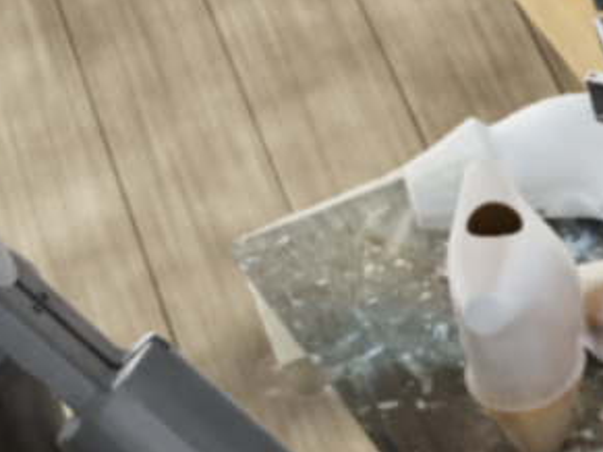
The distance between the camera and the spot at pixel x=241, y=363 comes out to 3.9 m.
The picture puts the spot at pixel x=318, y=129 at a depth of 4.2 m.
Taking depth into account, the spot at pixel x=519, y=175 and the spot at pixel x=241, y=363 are 0.8 m apart.
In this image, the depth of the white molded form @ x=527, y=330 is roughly 2.9 m.
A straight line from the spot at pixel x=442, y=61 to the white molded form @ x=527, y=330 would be 1.3 m long.
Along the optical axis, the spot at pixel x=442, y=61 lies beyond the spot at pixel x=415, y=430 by 1.2 m.
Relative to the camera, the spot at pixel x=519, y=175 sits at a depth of 3.2 m.
